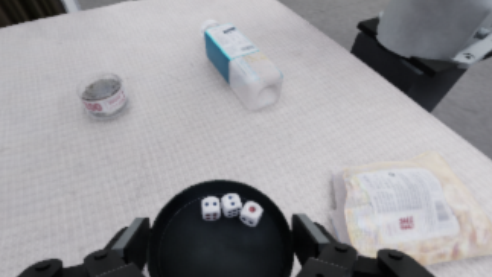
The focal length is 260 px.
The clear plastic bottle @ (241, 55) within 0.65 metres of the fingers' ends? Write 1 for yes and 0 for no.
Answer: 1
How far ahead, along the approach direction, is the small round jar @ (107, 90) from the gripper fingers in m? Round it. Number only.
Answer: 0.20
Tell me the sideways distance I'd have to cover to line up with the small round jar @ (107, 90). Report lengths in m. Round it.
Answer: left 0.15
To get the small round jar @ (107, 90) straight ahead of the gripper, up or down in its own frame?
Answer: up
